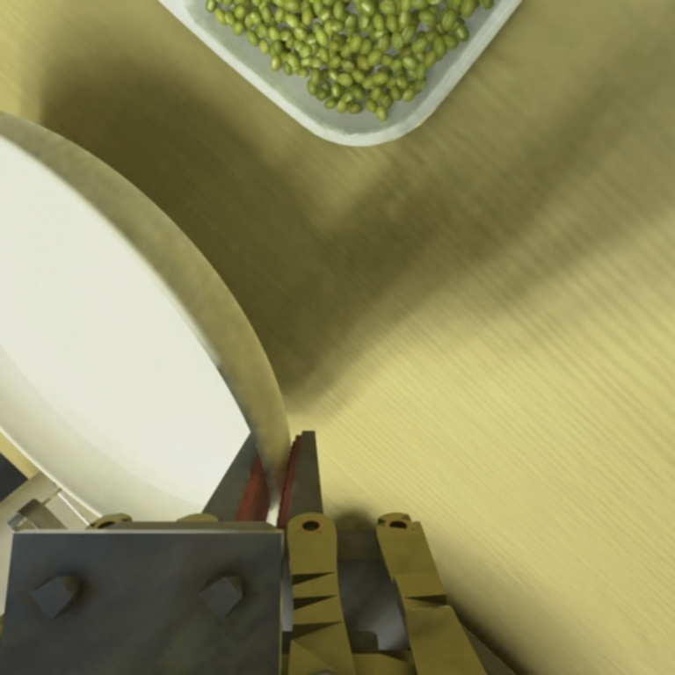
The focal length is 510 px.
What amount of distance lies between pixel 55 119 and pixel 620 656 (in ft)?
1.31

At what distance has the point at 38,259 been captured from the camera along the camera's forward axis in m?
0.21

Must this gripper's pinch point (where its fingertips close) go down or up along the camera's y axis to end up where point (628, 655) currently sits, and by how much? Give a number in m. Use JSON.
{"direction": "down", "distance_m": 0.117}

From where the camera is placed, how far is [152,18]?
0.657ft

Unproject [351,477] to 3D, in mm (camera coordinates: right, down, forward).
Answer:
(8, 82, 302)

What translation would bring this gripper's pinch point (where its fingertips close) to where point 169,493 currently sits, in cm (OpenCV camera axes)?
(-6.9, 3.7, 9.0)

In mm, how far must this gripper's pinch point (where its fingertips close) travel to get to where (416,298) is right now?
84

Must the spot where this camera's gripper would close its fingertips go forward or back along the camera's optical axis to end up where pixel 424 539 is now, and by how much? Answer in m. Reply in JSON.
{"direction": "back", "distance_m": 0.068}

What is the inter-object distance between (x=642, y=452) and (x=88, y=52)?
0.929 feet

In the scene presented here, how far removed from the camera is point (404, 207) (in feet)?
0.62

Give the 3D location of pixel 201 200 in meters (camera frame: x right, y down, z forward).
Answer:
(-0.064, -0.064, 0.241)

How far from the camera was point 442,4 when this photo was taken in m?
0.14

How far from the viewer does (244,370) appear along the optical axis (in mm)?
143

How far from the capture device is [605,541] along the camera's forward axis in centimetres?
22.8

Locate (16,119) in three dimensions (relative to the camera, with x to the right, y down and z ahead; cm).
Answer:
(-8.8, -5.9, 14.0)

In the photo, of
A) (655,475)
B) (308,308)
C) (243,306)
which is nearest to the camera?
(655,475)

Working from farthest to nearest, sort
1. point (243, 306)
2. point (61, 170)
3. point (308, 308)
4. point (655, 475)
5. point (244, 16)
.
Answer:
1. point (243, 306)
2. point (308, 308)
3. point (655, 475)
4. point (244, 16)
5. point (61, 170)

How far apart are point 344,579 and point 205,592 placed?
0.07 meters

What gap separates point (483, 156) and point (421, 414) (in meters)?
0.12

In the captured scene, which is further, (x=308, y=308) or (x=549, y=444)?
(x=308, y=308)

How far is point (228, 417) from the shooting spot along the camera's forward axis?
207mm

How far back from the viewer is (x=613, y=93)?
139 mm

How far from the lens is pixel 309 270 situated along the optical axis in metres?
0.23

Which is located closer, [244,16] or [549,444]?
[244,16]

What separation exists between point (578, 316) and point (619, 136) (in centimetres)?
6.0

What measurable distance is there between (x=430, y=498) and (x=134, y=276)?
0.612 feet

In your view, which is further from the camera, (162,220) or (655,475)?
(655,475)
